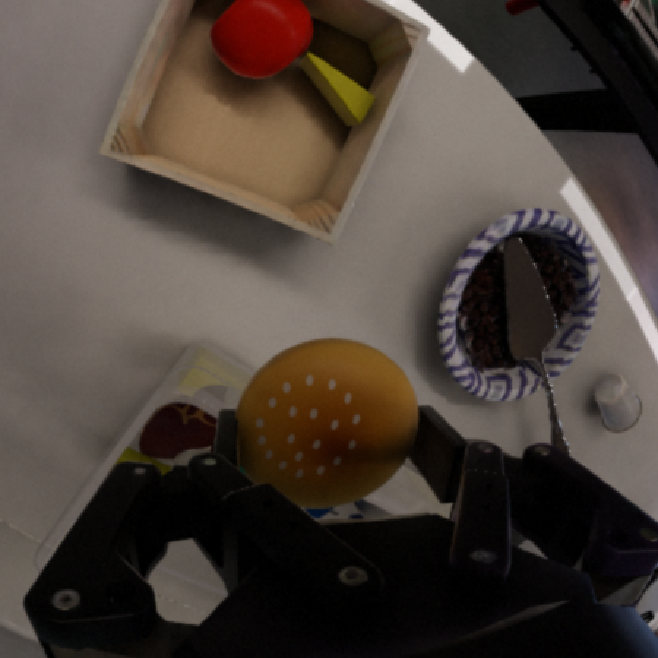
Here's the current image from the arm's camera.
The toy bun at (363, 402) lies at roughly 14cm from the camera.
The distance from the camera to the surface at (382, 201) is 29cm.
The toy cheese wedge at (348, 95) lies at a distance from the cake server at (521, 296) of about 18cm.
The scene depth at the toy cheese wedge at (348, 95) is 23cm.
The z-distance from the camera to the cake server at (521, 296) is 30cm.
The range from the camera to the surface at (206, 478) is 10cm.
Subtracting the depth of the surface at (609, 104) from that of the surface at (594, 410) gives -14cm.
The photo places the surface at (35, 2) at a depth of 18cm.
